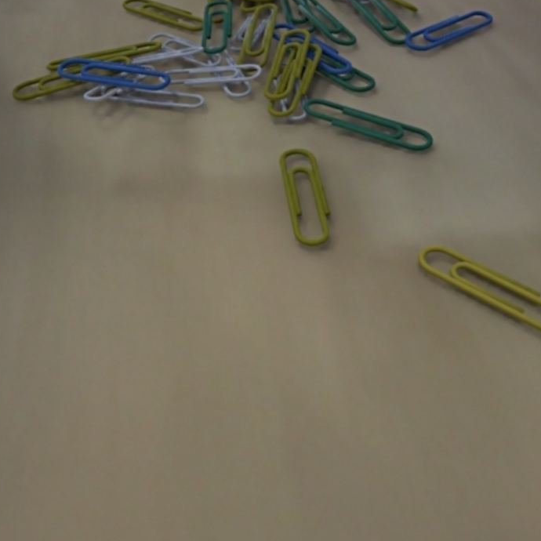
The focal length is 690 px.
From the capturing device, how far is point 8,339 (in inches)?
4.95

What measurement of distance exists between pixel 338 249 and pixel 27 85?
0.103 m

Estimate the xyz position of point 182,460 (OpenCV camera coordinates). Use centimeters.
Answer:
(-1.4, 3.0, 10.9)

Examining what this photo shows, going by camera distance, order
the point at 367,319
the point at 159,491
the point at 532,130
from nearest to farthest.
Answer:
the point at 159,491, the point at 367,319, the point at 532,130

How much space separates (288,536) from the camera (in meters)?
0.100

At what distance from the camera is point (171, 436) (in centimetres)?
11.2

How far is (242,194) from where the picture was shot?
15.7 cm

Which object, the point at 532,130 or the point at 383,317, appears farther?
the point at 532,130

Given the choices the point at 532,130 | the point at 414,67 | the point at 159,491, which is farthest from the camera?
the point at 414,67

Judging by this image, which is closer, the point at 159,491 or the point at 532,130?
the point at 159,491

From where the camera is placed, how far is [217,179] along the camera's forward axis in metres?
0.161

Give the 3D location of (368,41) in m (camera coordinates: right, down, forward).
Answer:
(0.029, -0.068, 0.209)

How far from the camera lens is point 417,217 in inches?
5.97

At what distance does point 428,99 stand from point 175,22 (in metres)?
0.082

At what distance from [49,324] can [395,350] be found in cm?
6.4

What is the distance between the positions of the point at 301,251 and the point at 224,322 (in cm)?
2.5

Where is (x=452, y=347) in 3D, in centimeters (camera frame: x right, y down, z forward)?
(3.3, 1.4, 12.6)

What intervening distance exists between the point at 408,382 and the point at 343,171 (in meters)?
0.061

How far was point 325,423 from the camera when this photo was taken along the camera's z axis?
114 millimetres

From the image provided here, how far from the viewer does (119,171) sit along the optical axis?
163mm

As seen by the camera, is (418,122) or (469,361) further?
(418,122)

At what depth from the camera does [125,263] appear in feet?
0.462

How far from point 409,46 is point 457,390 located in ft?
0.385
